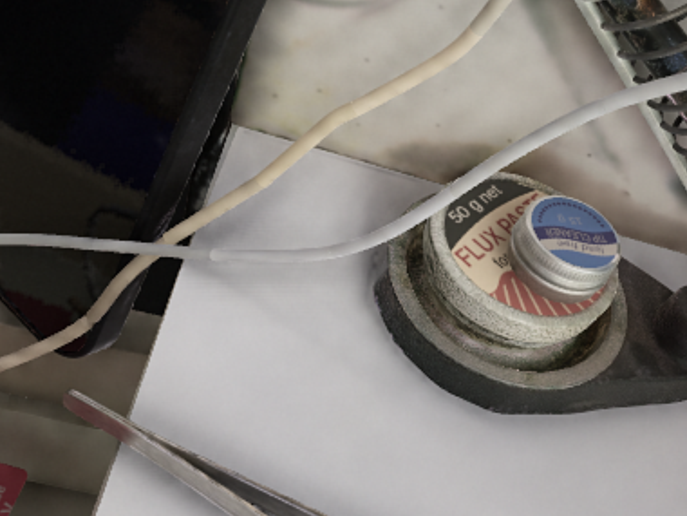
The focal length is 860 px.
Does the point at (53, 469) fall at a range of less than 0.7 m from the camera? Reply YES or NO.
YES
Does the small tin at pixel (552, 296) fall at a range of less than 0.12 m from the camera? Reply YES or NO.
NO
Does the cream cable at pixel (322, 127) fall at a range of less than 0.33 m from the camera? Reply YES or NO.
YES
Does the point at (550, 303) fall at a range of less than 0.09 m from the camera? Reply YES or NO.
NO
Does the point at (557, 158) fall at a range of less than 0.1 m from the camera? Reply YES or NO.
NO
